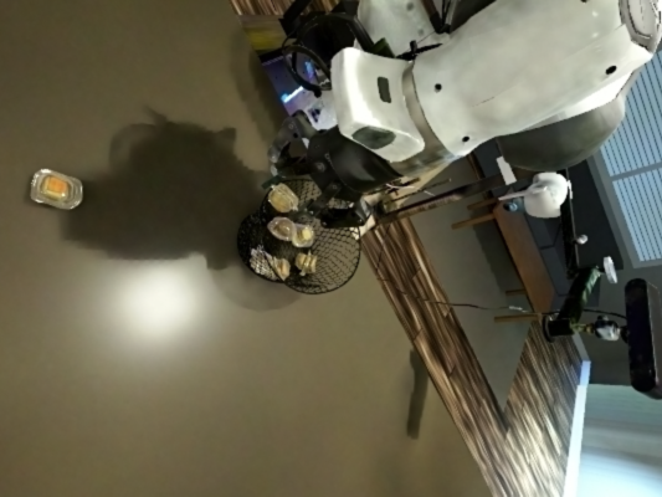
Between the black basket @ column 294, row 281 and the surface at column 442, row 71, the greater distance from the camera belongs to the black basket @ column 294, row 281.
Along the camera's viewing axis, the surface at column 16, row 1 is 420 mm out.
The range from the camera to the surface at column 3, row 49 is 401 mm.
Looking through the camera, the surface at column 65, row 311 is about 388 mm away.
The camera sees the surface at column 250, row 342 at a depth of 533 mm.
